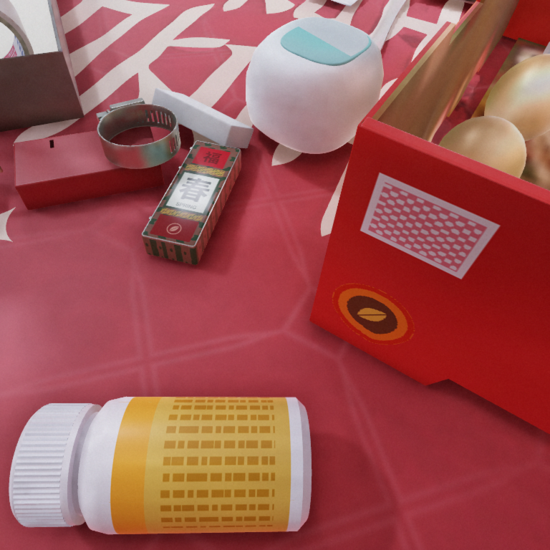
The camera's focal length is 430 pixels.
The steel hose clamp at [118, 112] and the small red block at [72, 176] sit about 3.8 cm from each other.
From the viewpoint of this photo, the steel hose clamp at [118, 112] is 20.5 cm away.
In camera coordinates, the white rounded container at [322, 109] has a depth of 20.4 cm.
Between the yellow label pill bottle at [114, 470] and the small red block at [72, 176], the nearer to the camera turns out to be the yellow label pill bottle.
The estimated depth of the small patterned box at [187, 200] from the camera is 19.3 cm.
